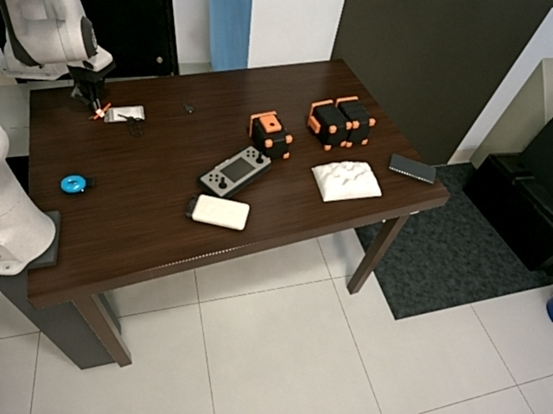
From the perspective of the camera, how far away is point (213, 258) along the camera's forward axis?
93.1 cm

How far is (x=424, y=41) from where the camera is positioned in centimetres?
156.8

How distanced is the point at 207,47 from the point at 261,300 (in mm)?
1667

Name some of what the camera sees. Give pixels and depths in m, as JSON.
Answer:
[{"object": "white puffy square", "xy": [352, 178], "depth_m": 1.075}, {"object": "blue ring", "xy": [69, 184], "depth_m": 0.949}]

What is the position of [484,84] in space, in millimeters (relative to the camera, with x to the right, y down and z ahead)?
(1014, -596, 1859)

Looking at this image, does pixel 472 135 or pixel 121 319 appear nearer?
pixel 121 319

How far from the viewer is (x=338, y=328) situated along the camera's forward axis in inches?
63.38

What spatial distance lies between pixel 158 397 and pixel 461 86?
188.0 centimetres

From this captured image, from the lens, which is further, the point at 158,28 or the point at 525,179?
the point at 158,28

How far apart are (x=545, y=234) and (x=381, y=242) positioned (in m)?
0.968

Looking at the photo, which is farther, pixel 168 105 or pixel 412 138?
pixel 412 138

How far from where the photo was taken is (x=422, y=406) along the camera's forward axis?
1.458m

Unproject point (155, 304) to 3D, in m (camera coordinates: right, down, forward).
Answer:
(-0.499, 0.406, 1.578)

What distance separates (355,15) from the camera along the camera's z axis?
1.396 m

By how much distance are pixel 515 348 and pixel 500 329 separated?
89 millimetres

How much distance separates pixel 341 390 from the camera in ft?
4.789

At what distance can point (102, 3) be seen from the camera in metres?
2.089

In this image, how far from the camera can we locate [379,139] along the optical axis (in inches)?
49.24
